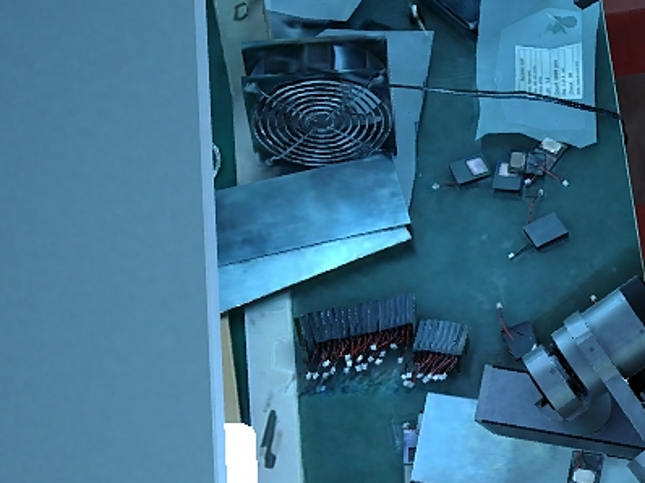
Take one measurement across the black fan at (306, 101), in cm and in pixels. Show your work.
Actual span ≈ 12.6 cm
Edge pixels: (244, 105), (393, 96)
Span in pixels = √((393 − 244)² + (105 − 96)²) = 149 px
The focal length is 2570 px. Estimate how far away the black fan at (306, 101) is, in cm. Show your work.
Depth = focal length × actual span ÷ span in pixels = 2570 × 12.6 ÷ 149 = 217.3 cm
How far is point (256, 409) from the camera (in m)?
2.106
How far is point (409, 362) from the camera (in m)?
2.103
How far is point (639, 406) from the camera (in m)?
1.700
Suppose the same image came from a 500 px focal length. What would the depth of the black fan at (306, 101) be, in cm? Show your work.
Depth = focal length × actual span ÷ span in pixels = 500 × 12.6 ÷ 149 = 42.3 cm
